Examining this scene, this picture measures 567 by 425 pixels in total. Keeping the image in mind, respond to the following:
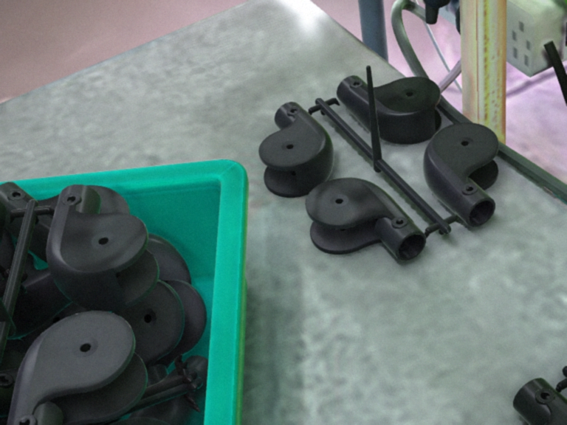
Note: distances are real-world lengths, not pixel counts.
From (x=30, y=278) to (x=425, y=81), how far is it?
29.2 centimetres

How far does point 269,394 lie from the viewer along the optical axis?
0.551 m

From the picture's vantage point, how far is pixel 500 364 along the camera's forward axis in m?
0.545

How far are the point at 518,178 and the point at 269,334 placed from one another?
0.188m

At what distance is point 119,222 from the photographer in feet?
1.578

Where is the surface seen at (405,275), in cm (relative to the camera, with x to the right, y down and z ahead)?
(7.0, 3.6, 60.0)

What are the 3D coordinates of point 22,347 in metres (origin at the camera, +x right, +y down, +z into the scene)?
(-0.142, 0.073, 0.572)

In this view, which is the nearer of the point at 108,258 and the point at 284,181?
the point at 108,258

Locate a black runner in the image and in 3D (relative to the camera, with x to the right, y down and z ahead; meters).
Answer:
(11, 288), at (-0.122, 0.034, 0.473)

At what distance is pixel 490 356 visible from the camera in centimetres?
55.0

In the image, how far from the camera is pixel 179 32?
0.823 meters

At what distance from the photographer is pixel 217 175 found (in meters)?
0.559

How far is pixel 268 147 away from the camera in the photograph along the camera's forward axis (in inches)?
26.01

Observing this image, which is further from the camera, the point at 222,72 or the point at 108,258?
the point at 222,72

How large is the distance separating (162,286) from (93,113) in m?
0.267

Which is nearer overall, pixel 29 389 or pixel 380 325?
pixel 29 389

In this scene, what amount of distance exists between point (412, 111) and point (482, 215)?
0.290ft

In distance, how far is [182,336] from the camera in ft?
1.787
